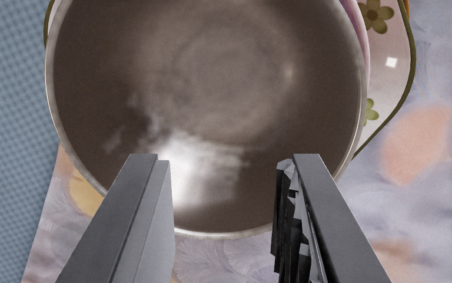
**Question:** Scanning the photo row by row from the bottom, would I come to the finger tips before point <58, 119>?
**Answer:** yes

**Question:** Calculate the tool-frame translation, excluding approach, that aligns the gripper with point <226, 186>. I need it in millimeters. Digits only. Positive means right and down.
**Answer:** 1, 46

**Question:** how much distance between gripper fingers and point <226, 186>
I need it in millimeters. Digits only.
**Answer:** 98

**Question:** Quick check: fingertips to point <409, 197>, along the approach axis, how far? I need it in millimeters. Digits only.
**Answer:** 160

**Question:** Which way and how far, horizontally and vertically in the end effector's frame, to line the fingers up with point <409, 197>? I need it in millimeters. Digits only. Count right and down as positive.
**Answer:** 135, 100

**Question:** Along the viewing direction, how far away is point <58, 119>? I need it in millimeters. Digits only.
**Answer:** 157

